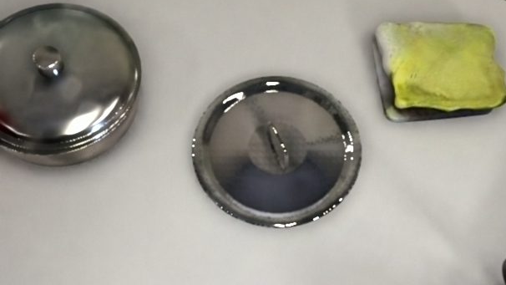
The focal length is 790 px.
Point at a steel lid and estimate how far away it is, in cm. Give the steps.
Pixel: (270, 138)
Endpoints: (192, 152), (362, 152)
Size in pixels = 362 - 192 = 170 px
Physical size ≈ 10.0 cm
Depth = focal length * physical size / size in pixels = 790 * 10.0 / 170 = 46.5 cm
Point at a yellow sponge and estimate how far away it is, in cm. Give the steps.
Pixel: (436, 75)
Endpoints: (376, 74), (497, 64)
Size in pixels = sqrt((497 - 376)^2 + (74 - 64)^2) = 121 px
Physical size ≈ 7.3 cm
Depth = focal length * physical size / size in pixels = 790 * 7.3 / 121 = 47.7 cm
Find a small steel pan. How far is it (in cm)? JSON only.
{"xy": [110, 138], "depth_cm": 44.6}
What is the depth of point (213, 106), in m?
0.470
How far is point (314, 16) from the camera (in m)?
0.503
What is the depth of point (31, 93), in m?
0.430
